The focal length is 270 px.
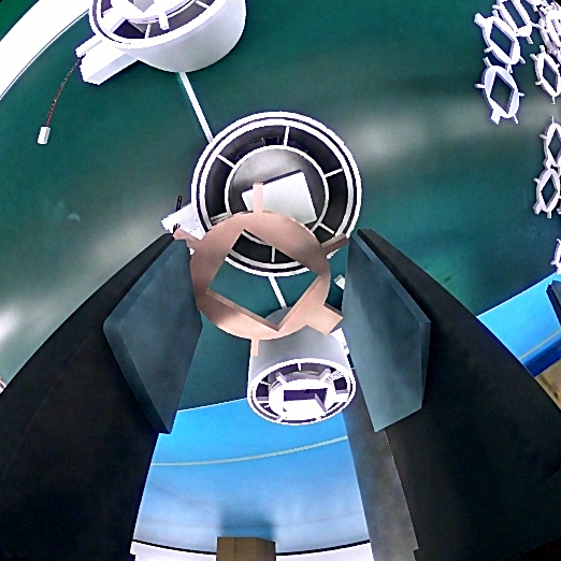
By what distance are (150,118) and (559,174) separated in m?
0.307

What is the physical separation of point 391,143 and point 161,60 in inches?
4.88

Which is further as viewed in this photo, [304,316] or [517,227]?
[517,227]

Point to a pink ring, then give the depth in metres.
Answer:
(216, 308), 0.073 metres

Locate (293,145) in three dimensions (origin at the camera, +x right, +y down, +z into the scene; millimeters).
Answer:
(6, -62, 114)

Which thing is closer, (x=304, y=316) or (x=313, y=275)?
(x=304, y=316)

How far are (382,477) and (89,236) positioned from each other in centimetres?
31.7

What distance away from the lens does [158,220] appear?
0.145 m

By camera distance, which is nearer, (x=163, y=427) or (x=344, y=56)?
(x=163, y=427)

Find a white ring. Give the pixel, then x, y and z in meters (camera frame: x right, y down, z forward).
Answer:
(493, 117), at (0.139, -0.106, 0.114)

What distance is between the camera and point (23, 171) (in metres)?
0.118

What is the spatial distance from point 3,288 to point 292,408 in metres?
0.276

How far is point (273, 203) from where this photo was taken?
0.285ft

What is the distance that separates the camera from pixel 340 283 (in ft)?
0.418

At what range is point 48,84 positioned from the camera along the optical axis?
9.4cm

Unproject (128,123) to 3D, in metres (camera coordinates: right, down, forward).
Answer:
(-0.085, -0.088, 0.117)

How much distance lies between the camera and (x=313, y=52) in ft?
0.345

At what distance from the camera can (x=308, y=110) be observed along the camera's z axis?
121 mm

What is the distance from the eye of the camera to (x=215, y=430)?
1.534m
